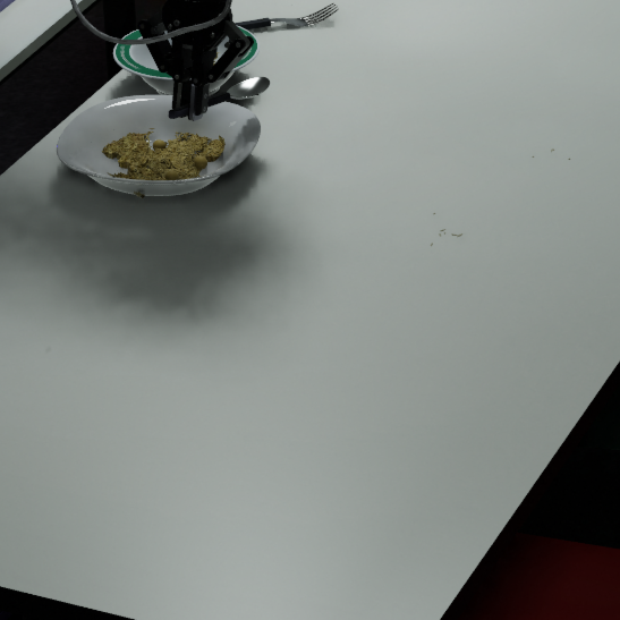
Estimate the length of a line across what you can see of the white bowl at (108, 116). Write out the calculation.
Physical span ≈ 21.5 cm
Edge pixels: (56, 145), (255, 145)
Apparent span = 255 − 56 = 199 px
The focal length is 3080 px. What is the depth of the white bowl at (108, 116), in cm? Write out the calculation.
Distance from the camera = focal length × physical span / apparent span = 3080 × 21.5 / 199 = 332.8 cm
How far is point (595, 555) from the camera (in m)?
3.11
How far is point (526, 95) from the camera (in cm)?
344.3
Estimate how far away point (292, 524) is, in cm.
269.1
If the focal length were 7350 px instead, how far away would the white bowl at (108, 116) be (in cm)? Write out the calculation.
Distance from the camera = focal length × physical span / apparent span = 7350 × 21.5 / 199 = 794.1 cm
